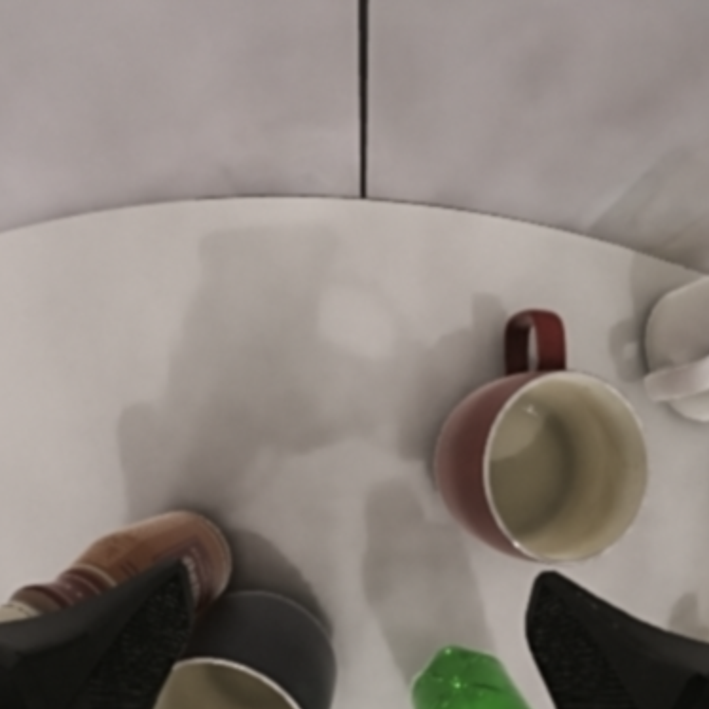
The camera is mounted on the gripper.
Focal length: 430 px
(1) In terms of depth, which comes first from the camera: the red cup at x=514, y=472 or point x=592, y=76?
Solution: point x=592, y=76
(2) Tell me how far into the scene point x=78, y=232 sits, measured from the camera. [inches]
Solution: 11.1in
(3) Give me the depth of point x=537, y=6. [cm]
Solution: 12.0cm
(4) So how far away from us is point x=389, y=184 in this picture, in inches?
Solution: 10.2in
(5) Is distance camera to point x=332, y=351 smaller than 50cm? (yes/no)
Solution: yes
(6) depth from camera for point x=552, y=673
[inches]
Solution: 3.2in
